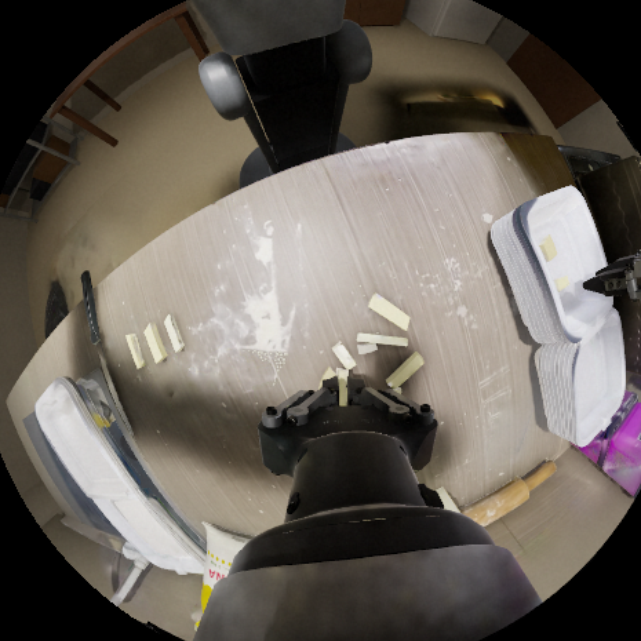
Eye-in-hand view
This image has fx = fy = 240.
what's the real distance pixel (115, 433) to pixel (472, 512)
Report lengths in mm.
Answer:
about 830 millimetres
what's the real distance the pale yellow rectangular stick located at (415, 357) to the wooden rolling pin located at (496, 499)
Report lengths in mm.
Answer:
about 305 millimetres
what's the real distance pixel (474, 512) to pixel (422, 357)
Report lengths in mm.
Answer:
about 290 millimetres
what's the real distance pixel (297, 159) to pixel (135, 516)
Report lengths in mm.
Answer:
about 974 millimetres
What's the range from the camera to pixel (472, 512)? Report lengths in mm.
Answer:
about 246 millimetres
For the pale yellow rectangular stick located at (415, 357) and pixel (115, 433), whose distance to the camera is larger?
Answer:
pixel (115, 433)
